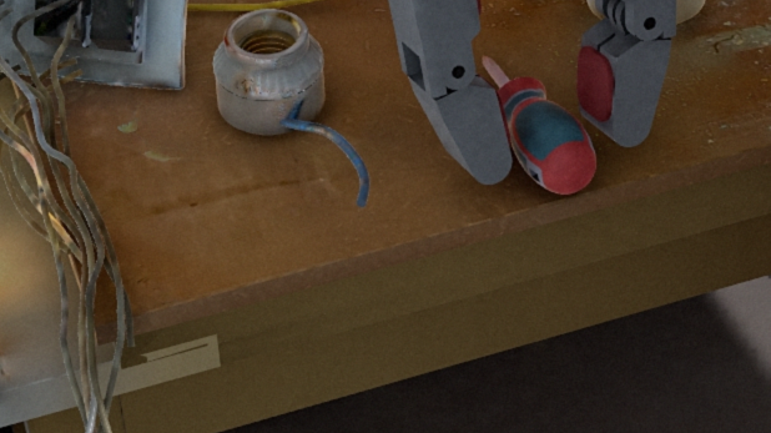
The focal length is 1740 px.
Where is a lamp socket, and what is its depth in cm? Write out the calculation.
Location: (268, 60)
Edge pixels: (265, 8), (272, 134)
Size in pixels = √((272 - 265)² + (134 - 8)²) = 126 px
Actual size ≈ 6.0 cm
Distance = focal length × actual size / size in pixels = 1740 × 6.0 / 126 = 82.9 cm
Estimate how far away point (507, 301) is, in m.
0.876
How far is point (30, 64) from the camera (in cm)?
80.8
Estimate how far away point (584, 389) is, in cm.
168.5
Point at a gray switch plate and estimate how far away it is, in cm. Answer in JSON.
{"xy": [136, 10], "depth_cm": 83.6}
